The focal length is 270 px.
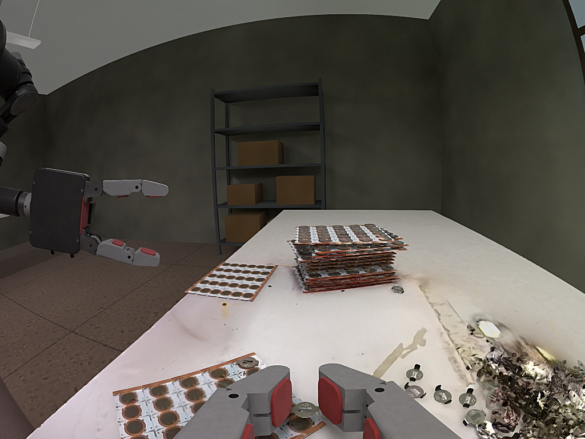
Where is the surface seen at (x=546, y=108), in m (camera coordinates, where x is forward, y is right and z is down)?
(1.037, 1.552, -0.679)

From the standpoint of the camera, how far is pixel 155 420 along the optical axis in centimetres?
15.6

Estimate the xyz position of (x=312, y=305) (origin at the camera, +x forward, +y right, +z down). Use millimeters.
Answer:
(366, 28, 120)

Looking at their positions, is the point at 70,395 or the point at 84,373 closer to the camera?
the point at 70,395

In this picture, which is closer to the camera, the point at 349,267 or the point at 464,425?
the point at 464,425

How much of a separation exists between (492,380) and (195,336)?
1.048ft

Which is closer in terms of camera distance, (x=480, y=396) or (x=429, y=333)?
(x=480, y=396)

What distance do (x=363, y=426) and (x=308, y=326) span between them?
182 mm

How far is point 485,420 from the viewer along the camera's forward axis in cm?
13.5

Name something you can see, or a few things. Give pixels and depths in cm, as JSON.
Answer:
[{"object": "filled circuit board", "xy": [339, 272], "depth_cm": 41.2}, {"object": "empty circuit board", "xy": [235, 284], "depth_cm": 43.6}]

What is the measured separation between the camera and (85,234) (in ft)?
1.277

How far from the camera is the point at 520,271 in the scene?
1.300ft

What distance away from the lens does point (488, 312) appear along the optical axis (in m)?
0.291

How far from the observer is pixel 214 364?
23.9cm

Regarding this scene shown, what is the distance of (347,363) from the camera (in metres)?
0.241

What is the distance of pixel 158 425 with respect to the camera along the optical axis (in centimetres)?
15.2

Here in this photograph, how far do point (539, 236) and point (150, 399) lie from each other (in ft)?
6.566

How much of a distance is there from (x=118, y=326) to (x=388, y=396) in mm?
1936
